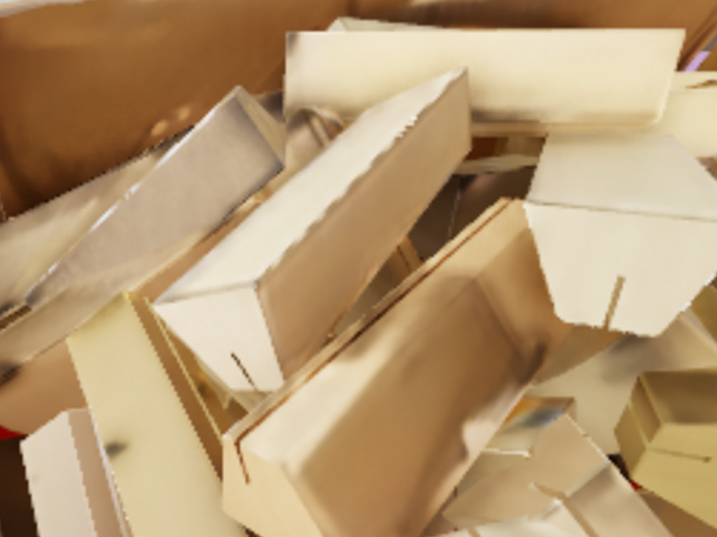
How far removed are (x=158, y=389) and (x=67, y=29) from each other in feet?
0.340

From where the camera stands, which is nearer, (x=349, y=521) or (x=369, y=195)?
(x=349, y=521)

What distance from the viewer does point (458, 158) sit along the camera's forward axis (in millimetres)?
153

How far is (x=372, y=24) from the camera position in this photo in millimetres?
202

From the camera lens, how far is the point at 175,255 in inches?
5.47

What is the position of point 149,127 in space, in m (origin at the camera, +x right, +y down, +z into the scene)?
(-0.071, -0.048, 0.180)

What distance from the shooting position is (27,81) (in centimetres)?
14.3

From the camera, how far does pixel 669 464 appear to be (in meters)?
0.108

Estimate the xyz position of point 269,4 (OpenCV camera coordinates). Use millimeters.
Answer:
(-30, -84, 183)

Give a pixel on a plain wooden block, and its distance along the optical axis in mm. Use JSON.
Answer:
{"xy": [332, 458], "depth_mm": 76}

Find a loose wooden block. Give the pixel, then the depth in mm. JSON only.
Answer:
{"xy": [632, 255], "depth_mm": 104}

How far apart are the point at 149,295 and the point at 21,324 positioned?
0.143ft

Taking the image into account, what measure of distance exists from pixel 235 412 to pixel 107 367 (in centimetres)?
5.4

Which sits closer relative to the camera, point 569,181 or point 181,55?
point 569,181

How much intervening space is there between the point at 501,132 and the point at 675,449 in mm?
106

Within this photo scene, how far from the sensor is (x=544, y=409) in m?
0.116

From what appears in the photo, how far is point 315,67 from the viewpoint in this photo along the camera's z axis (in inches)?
6.36

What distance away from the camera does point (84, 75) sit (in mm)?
154

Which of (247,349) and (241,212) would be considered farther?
(241,212)
